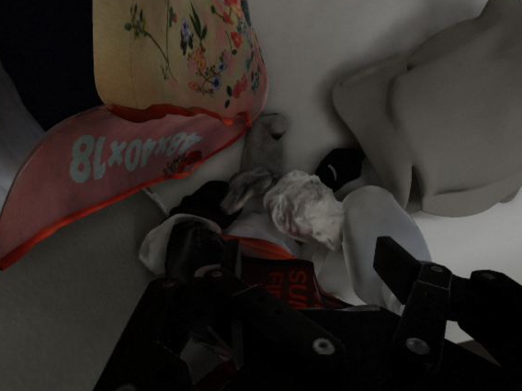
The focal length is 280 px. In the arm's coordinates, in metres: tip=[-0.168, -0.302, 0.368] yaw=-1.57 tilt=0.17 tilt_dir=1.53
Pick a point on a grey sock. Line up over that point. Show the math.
Grey sock: at (265, 132)
Where the gripper would land: (307, 162)
Gap right in the image ≈ -0.078 m
Gap up in the image ≈ 0.055 m
Image right, in the arm's axes = (cos(yaw), sin(yaw)) = (cos(-1.57), sin(-1.57)) = (0.001, -1.000)
Image up, in the arm's axes = (-sin(yaw), cos(yaw)) = (1.000, 0.001)
Move = gap right · image right + gap up · image up = -0.078 · (0.001, -1.000) + 0.055 · (1.000, 0.001) = (0.055, 0.078) m
Target = tip + move = (-0.168, -0.302) + (0.055, 0.078) = (-0.113, -0.224) m
Length of the move = √(0.055² + 0.078²) = 0.095 m
Lined up to begin with (within 0.02 m)? 0.095 ≥ 0.02, so no
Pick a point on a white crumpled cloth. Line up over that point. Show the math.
White crumpled cloth: at (322, 217)
Where the gripper would land: (307, 162)
Gap right in the image ≈ 0.025 m
Gap up in the image ≈ -0.057 m
Image right, in the arm's axes = (cos(yaw), sin(yaw)) = (cos(-1.57), sin(-1.57)) = (0.001, -1.000)
Image up, in the arm's axes = (-sin(yaw), cos(yaw)) = (1.000, 0.001)
Move = gap right · image right + gap up · image up = 0.025 · (0.001, -1.000) + (-0.057) · (1.000, 0.001) = (-0.057, -0.025) m
Target = tip + move = (-0.168, -0.302) + (-0.057, -0.025) = (-0.225, -0.327) m
Length of the move = √((-0.057)² + (-0.025)²) = 0.062 m
Lined up to begin with (within 0.02 m)? 0.062 ≥ 0.02, so no
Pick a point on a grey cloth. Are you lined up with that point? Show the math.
Grey cloth: at (509, 68)
Where the gripper would land: (307, 162)
Gap right in the image ≈ 0.258 m
Gap up in the image ≈ 0.139 m
Image right, in the arm's axes = (cos(yaw), sin(yaw)) = (cos(-1.57), sin(-1.57)) = (0.001, -1.000)
Image up, in the arm's axes = (-sin(yaw), cos(yaw)) = (1.000, 0.001)
Move = gap right · image right + gap up · image up = 0.258 · (0.001, -1.000) + 0.139 · (1.000, 0.001) = (0.139, -0.258) m
Target = tip + move = (-0.168, -0.302) + (0.139, -0.258) = (-0.029, -0.560) m
Length of the move = √(0.139² + (-0.258)²) = 0.293 m
Lined up (within 0.02 m)? 0.293 ≥ 0.02, so no
